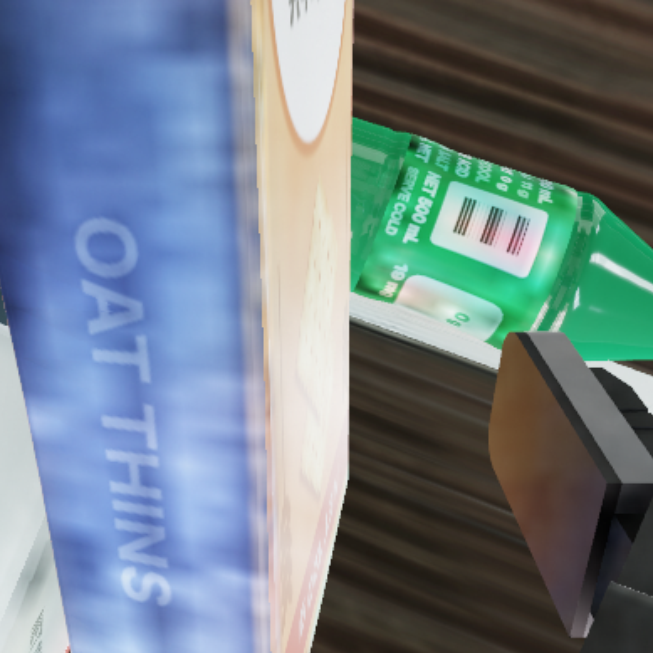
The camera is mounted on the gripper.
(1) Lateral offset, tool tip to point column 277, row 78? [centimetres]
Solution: right by 0.5 cm
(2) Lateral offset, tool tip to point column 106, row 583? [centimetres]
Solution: left by 2.1 cm
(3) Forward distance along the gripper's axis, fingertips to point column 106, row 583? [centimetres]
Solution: 0.5 cm
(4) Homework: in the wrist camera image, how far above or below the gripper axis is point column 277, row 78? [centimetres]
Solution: up by 4.1 cm
